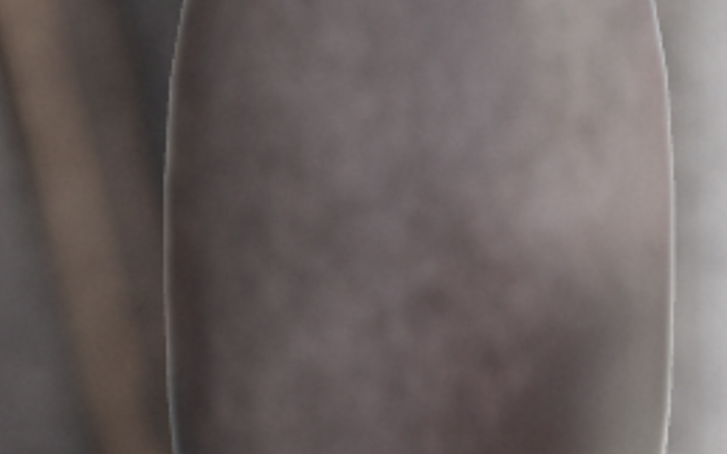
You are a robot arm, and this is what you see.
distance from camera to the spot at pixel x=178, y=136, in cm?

Approx. 14.8 cm

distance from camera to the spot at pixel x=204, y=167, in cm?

Approx. 14.5 cm

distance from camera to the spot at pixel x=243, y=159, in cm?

Approx. 14.3 cm

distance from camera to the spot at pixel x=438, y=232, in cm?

Approx. 14.2 cm

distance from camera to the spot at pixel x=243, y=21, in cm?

Approx. 14.2 cm

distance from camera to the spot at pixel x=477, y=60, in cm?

Approx. 14.0 cm

